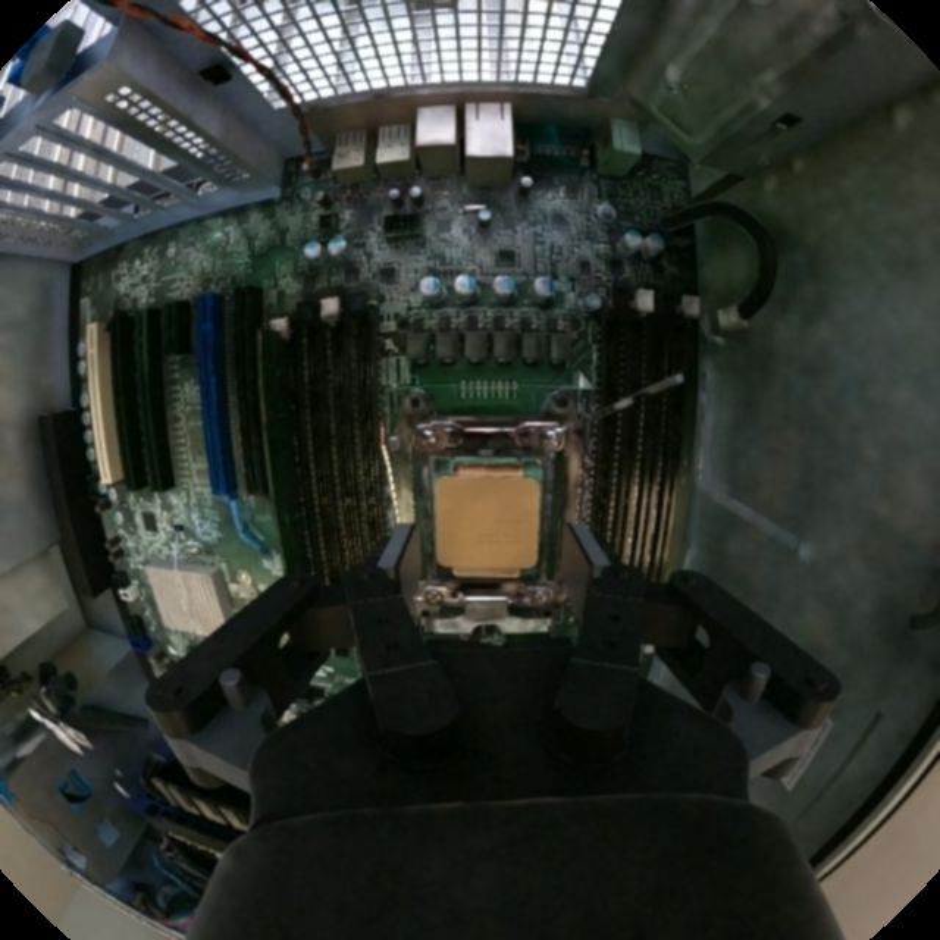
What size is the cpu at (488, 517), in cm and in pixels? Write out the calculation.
Actual size ≈ 4.4 cm
Edge pixels: (433, 517), (540, 517)
Size in pixels = 540 − 433 = 107 px
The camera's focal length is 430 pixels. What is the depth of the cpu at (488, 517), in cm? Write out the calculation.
Depth = focal length × actual size ÷ size in pixels = 430 × 4.4 ÷ 107 = 17.7 cm
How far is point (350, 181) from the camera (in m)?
0.143
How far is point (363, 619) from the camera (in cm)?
8.1
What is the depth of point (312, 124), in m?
0.116
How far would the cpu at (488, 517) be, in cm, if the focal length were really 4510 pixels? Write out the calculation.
Depth = focal length × actual size ÷ size in pixels = 4510 × 4.4 ÷ 107 = 185.5 cm
